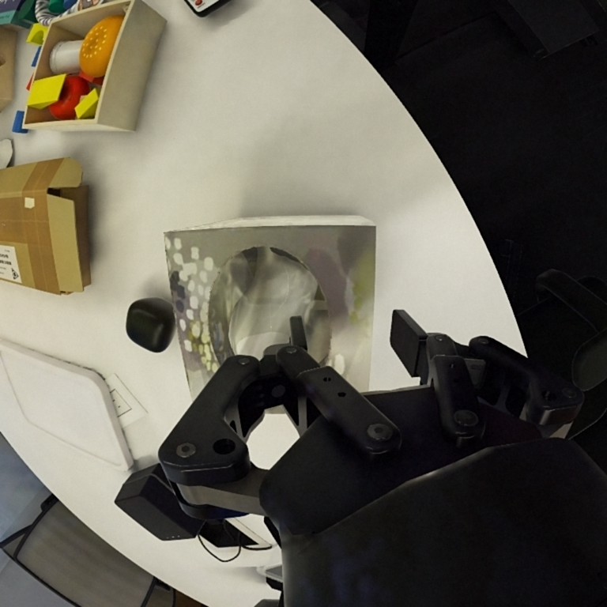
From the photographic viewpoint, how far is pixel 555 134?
760 millimetres

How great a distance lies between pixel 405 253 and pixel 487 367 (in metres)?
0.169

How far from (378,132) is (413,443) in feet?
0.820

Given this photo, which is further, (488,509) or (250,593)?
(250,593)

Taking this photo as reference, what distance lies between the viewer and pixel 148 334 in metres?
0.277

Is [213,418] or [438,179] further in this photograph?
[438,179]

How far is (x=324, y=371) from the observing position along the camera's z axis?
0.323ft

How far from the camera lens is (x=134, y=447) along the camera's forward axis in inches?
16.39

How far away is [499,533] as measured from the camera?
2.6cm

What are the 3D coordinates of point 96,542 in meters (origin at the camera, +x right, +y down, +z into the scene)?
(-0.765, 0.882, 0.730)

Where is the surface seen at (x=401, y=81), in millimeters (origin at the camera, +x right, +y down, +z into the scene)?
(286, -645, 720)

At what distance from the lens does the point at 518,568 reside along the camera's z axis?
0.067ft

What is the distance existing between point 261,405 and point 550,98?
1.354 meters

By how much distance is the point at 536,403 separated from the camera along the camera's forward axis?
0.079 m

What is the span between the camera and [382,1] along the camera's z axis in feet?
1.307

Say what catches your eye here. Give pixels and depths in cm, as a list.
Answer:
- wooden block tray (114, 117): 21.6 cm
- white flat board (84, 420): 39.6 cm

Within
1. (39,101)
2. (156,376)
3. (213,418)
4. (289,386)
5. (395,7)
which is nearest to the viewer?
(213,418)

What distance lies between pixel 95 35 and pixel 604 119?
5.182 feet
